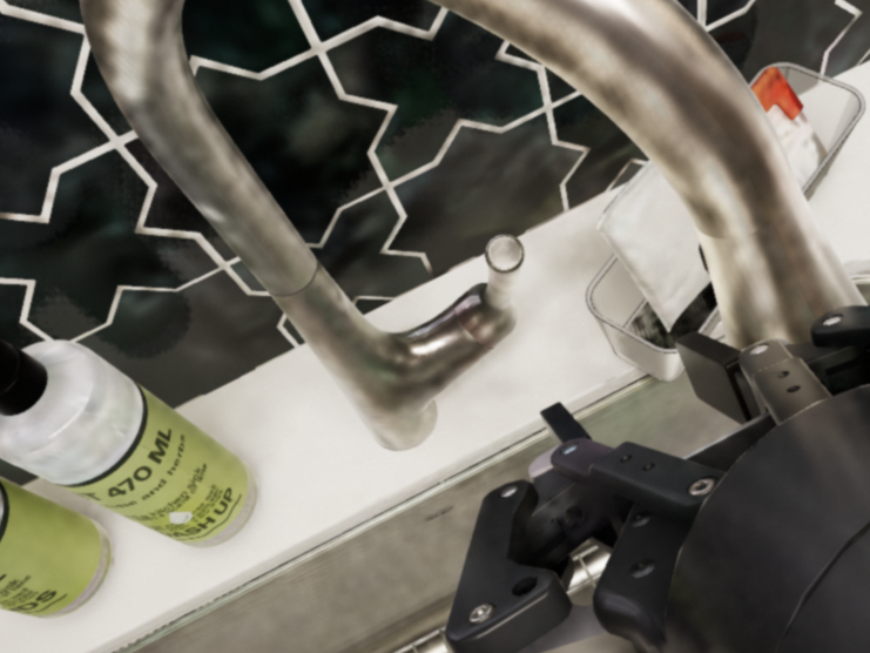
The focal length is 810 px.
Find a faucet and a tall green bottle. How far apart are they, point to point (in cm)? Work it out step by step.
Faucet: pixel (351, 357), depth: about 43.4 cm
Tall green bottle: pixel (169, 459), depth: about 43.3 cm
Offset in the image plane: about 11.1 cm
Depth offset = 43.4 - 43.3 = 0.1 cm
Distance = sqrt(offset in the image plane^2 + depth offset^2) = sqrt(11.1^2 + 0.1^2) = 11.1 cm
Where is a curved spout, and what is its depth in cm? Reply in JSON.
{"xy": [571, 24], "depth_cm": 16.8}
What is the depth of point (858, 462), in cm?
10.2
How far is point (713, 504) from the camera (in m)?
0.12
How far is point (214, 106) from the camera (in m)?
0.39
